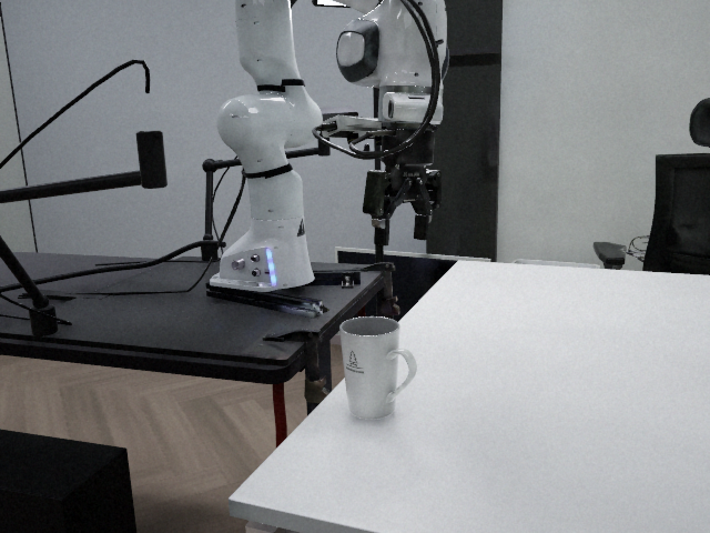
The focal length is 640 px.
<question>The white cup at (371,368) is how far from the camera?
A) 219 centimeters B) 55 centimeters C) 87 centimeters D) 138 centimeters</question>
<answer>C) 87 centimeters</answer>
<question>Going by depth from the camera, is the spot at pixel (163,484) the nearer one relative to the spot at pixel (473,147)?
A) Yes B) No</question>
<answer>A) Yes</answer>
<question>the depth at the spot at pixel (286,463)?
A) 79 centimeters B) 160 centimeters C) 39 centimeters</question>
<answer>A) 79 centimeters</answer>
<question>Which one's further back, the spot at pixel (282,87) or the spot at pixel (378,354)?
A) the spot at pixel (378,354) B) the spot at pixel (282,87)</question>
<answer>B) the spot at pixel (282,87)</answer>
